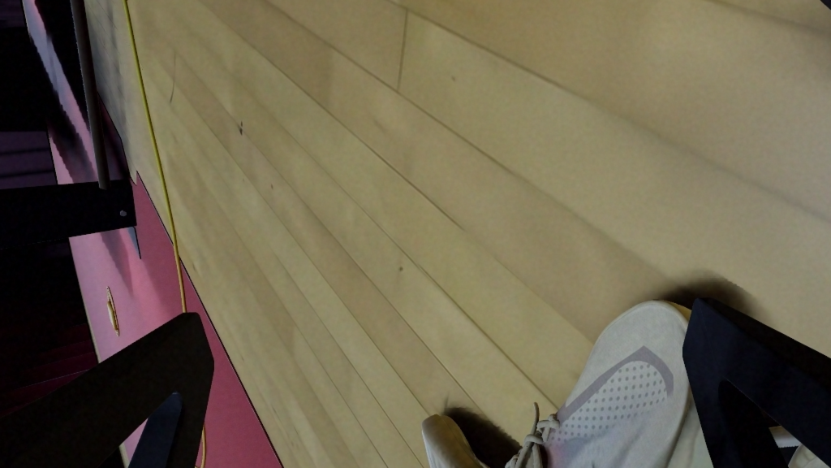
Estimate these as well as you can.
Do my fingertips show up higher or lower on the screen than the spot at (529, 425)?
The fingertips are higher in the photo.
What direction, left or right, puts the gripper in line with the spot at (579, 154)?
The spot at (579, 154) is positioned to the gripper's right.
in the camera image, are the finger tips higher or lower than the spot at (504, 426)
The finger tips are higher in the camera image.
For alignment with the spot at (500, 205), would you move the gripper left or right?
With respect to the fingers, the spot at (500, 205) is located on the right.
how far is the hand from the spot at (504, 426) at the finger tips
The distance from the fingertips to the spot at (504, 426) is 0.352 m.
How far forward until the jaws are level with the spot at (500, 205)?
In the gripper's forward direction, the gap from the tips to the spot at (500, 205) measures 0.257 m.
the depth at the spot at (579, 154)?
The spot at (579, 154) is at a depth of 0.335 m.
